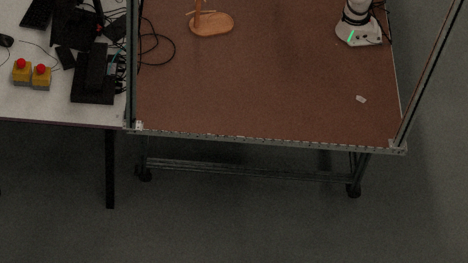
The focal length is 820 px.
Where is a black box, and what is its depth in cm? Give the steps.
Location: (87, 88)
Opposite edges: (94, 104), (102, 42)
Size in pixels = √((102 - 94)² + (104 - 42)²) = 63 px
Actual size ≈ 28.3 cm
Depth = focal length × actual size / size in pixels = 820 × 28.3 / 63 = 368.3 cm
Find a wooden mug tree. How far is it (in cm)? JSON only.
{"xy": [209, 25], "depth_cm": 388.8}
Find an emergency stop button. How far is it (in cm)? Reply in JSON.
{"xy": [44, 81], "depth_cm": 350.7}
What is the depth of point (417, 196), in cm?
422.7
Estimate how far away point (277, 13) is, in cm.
399.7
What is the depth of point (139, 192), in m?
4.094
